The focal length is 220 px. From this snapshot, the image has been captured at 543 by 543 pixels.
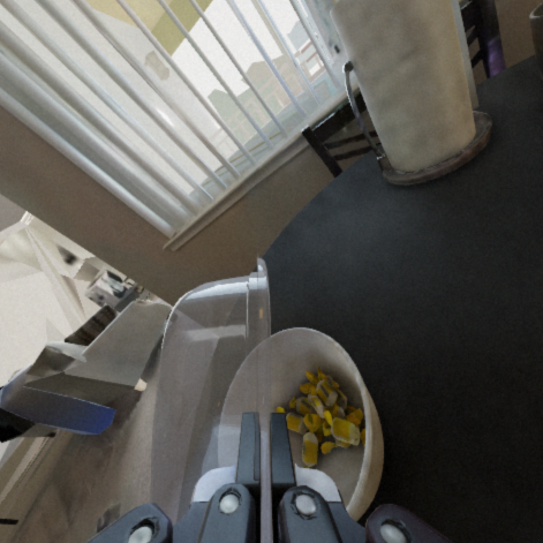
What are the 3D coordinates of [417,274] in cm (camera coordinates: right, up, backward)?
(18.7, 0.2, -30.0)

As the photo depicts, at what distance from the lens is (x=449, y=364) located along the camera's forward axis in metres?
0.231

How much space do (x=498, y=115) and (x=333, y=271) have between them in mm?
386

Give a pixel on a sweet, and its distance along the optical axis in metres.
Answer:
[324, 394], 0.249 metres

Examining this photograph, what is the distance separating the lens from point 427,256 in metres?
0.306

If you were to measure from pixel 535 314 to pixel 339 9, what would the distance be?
41.8 cm

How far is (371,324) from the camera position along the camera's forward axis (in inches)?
11.82

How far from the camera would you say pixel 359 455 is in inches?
8.97

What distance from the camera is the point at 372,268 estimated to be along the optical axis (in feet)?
1.147

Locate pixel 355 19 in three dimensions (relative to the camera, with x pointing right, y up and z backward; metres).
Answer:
(0.111, 0.338, -0.262)

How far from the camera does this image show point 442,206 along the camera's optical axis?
336mm

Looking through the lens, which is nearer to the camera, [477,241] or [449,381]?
[449,381]

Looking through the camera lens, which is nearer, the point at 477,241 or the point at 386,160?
the point at 477,241

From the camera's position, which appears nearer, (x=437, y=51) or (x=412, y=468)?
(x=412, y=468)

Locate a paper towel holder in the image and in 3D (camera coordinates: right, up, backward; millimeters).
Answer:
[469,152], at (307, 191, -342)

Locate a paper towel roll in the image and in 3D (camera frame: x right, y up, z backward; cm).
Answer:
(415,60), at (19.1, 28.6, -27.5)

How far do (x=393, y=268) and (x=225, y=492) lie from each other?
330mm

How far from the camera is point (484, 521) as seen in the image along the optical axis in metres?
0.176

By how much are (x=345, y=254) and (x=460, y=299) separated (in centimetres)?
17.8

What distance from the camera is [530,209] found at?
26.1 cm
